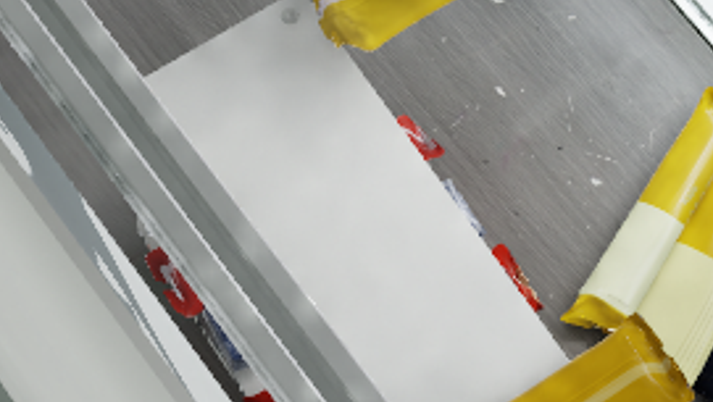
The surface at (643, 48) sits 2.11 m from the camera.
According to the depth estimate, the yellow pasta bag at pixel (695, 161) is 2.02 m from the camera.
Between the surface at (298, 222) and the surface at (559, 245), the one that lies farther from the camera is the surface at (559, 245).
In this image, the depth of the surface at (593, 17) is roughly 2.12 m.
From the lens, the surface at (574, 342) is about 2.00 m away.
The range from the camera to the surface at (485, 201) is 2.05 m.
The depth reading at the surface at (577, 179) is 2.06 m.
